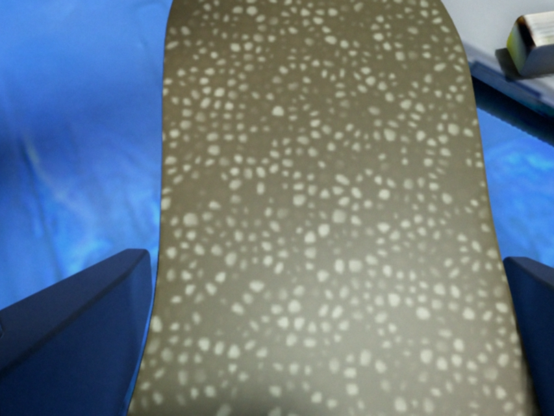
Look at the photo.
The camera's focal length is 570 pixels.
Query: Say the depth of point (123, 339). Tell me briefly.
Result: 0.092 meters or so.
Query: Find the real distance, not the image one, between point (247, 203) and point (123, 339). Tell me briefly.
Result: My estimate is 0.032 meters.
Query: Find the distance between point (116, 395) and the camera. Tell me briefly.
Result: Roughly 0.091 meters from the viewpoint.
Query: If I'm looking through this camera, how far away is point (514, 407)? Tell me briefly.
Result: Close to 0.092 meters.
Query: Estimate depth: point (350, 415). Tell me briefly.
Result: I'd say 0.091 meters.
